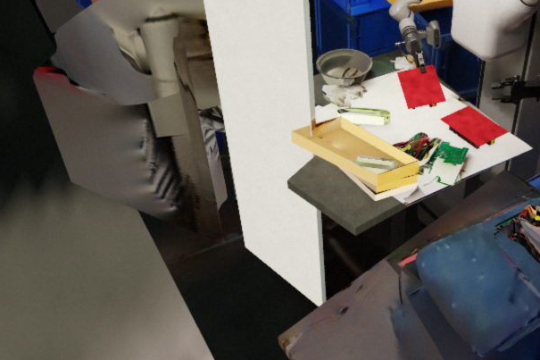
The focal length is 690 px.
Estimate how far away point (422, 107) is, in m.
2.31
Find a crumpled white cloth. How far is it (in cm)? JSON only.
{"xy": [340, 95], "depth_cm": 233.5}
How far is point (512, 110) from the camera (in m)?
2.42
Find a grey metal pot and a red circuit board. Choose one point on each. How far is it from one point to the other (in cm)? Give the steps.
Grey metal pot: at (333, 63), depth ≈ 247.5 cm
Red circuit board: at (429, 84), depth ≈ 225.3 cm
Difference across the image ≈ 34.2 cm
Depth difference = 247.5 − 225.3 = 22.2 cm
Straight-line distance = √(difference across the image² + depth difference²) = √(34.2² + 22.2²) = 40.8 cm
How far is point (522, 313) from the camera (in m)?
1.70
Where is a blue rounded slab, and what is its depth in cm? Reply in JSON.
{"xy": [467, 272], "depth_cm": 180.7}
